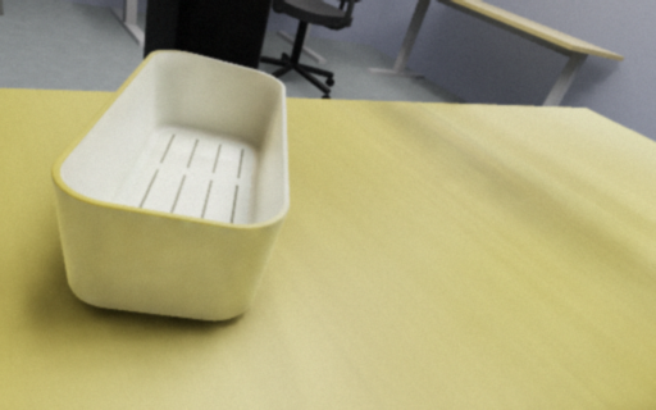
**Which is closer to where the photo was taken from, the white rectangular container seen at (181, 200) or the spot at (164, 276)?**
The spot at (164, 276)

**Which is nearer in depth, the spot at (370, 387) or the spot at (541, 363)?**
The spot at (370, 387)

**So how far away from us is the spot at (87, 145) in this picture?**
15.6 centimeters

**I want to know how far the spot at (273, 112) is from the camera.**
26.1 centimeters

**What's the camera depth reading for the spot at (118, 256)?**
13.7 centimeters

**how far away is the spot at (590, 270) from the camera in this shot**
28.3 centimeters

